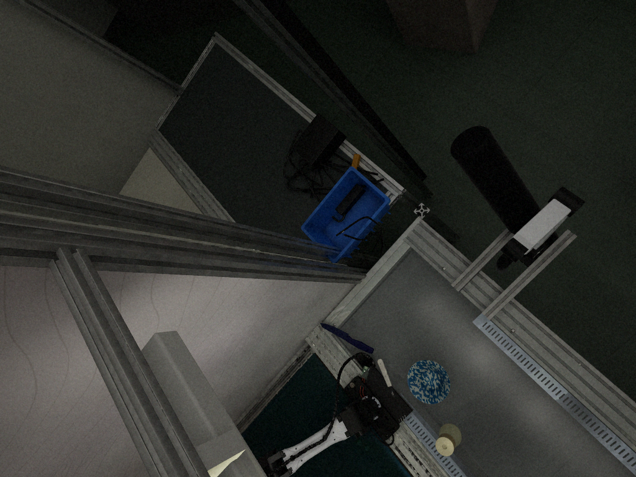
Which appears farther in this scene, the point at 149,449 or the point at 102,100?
the point at 102,100

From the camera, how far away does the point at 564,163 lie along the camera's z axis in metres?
1.741

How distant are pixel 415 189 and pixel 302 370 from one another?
3.755 ft

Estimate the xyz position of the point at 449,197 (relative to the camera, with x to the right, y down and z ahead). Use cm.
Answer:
(66.9, -21.0, 196.0)

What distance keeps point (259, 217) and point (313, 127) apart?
417mm

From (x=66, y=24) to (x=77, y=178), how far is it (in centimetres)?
71.5

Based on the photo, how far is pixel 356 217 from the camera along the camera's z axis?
1.354 metres

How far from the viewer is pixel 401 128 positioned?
212.6cm

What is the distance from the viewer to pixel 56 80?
152.7 centimetres

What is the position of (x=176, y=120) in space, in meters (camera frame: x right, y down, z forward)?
(-0.687, -0.573, 1.865)

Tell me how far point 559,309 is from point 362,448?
1.076 m

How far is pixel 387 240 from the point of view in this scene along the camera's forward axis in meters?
2.085

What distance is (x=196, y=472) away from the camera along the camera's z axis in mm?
339

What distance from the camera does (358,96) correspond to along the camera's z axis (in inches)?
46.72

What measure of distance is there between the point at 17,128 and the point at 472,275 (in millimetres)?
1803

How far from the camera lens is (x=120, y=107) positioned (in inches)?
69.47

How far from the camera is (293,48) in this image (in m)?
0.800

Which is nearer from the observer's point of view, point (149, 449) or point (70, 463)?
point (149, 449)

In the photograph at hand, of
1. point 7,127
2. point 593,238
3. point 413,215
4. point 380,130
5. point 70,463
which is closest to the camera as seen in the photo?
point 70,463

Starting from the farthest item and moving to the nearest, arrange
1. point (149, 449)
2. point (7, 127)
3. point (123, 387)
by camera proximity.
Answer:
point (7, 127)
point (123, 387)
point (149, 449)

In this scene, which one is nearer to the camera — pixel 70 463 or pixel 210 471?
pixel 210 471

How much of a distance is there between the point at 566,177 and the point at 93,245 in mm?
1897

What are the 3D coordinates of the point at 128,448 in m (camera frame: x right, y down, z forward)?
(-0.490, 0.542, 0.995)
